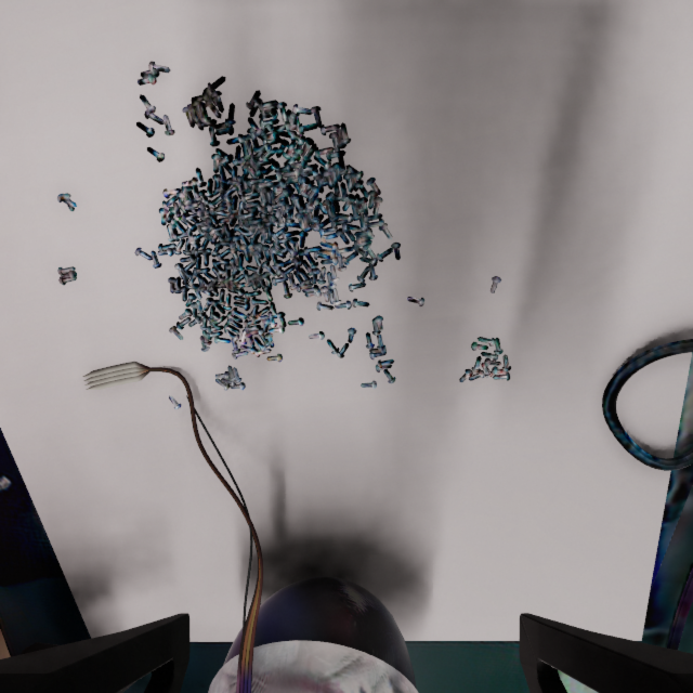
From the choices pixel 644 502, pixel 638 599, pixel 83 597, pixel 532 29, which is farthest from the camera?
pixel 83 597

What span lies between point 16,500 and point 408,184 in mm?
285

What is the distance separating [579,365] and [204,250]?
17.5 centimetres

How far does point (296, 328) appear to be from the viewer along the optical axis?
24.8cm

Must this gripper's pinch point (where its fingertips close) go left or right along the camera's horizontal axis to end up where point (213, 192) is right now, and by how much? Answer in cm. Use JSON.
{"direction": "left", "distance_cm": 5.7}

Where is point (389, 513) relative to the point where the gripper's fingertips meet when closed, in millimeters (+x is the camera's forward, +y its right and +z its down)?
(128, 21, 3)

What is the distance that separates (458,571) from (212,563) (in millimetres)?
144

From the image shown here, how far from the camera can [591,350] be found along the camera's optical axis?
239 mm

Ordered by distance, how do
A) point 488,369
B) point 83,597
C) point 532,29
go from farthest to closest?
point 83,597
point 488,369
point 532,29

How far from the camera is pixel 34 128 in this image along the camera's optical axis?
8.63 inches

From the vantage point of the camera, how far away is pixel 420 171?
0.213 m

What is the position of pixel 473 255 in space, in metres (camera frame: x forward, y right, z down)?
(0.226, 0.054, -0.039)

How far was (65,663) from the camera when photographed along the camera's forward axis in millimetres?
98

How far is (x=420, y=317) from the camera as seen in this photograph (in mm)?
240

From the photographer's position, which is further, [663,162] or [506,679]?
[506,679]

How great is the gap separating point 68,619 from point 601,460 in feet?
1.139

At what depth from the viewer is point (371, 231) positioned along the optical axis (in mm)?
224

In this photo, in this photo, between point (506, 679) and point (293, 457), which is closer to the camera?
point (293, 457)

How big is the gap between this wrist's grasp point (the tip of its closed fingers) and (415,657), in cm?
21.6

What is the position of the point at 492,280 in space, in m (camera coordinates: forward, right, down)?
(0.230, 0.062, -0.028)

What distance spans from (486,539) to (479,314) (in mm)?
133

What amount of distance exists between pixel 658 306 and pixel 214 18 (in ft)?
0.693

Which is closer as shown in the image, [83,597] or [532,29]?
[532,29]

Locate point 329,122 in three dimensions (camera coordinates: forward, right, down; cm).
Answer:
(20.9, -0.7, -8.7)

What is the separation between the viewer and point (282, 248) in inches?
9.06

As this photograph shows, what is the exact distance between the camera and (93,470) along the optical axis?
0.968ft

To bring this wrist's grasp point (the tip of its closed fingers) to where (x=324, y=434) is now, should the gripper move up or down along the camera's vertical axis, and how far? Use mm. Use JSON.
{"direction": "up", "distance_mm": 42}
